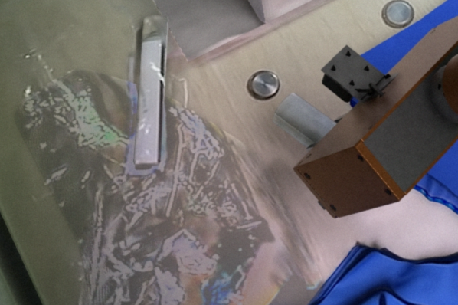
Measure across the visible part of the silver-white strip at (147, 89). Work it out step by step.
Physical size ≈ 2.1 cm
Edges: (137, 89), (164, 91)
Size in the image = √((164 - 137)² + (91 - 89)²) = 27 px
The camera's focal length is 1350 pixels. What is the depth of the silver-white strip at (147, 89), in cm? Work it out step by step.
Depth = focal length · physical size / size in the image = 1350 · 2.1 / 27 = 105.0 cm
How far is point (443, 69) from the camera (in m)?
0.828
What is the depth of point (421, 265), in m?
0.978
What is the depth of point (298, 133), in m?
0.977
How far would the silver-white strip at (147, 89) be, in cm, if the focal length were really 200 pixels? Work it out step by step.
Depth = focal length · physical size / size in the image = 200 · 2.1 / 27 = 15.6 cm
